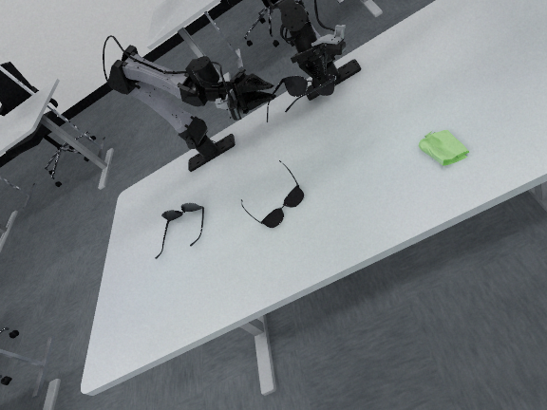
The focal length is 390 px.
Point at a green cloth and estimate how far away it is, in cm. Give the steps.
Position in the image: (447, 149)
Opposite edges: (434, 159), (454, 136)
Span in the image = √((454 − 434)² + (159 − 136)²) = 30 px
Real span ≈ 7.4 cm
Depth = focal length × real span ÷ span in the image = 390 × 7.4 ÷ 30 = 96.2 cm
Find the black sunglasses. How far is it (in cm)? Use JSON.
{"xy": [185, 206], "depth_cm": 124.9}
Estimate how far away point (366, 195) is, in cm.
97.2
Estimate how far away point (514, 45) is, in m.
1.021
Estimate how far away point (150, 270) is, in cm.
121.4
